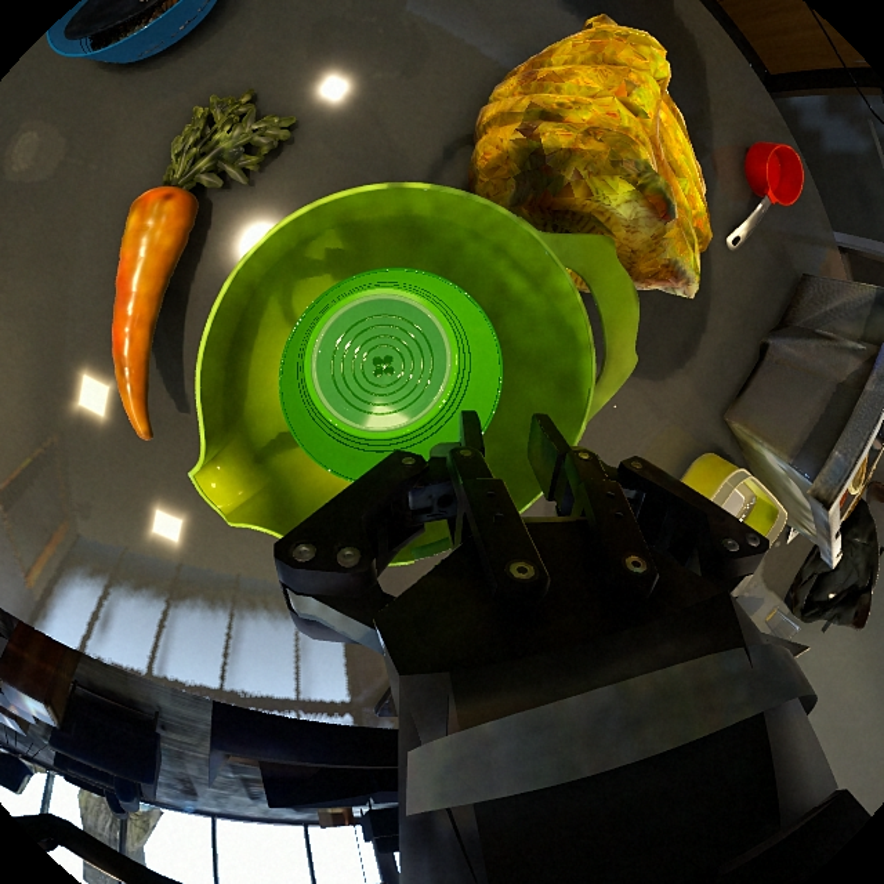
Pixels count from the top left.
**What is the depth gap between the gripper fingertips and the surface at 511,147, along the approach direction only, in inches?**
2.3 inches

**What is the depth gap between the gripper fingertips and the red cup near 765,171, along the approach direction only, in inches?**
5.0 inches

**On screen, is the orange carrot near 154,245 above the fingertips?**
yes

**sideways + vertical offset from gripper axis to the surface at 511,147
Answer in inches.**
right by 0.4 inches, then up by 5.4 inches

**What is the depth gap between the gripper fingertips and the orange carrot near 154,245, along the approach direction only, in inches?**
0.8 inches

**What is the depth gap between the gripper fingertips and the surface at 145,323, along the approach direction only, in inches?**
0.7 inches

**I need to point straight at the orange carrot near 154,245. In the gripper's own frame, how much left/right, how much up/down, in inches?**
left by 6.8 inches, then up by 3.8 inches

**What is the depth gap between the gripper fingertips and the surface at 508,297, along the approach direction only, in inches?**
2.8 inches

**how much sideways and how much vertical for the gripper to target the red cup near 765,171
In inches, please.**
right by 10.2 inches, then up by 7.6 inches

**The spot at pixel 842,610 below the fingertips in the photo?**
yes

